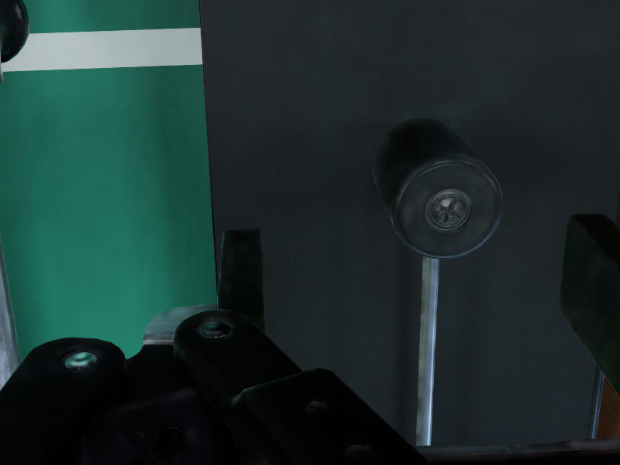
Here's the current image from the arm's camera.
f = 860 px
The dark cylinder at x=448, y=223 sits 8.0in from the camera.
Pixel x=9, y=262 sits 14.1in from the camera.
Pixel x=398, y=366 sits 10.1in from the camera.
Pixel x=482, y=381 sits 10.3in from the camera.
Pixel x=341, y=252 sits 9.5in from the camera.
Pixel x=162, y=453 sits 4.8in from the camera.
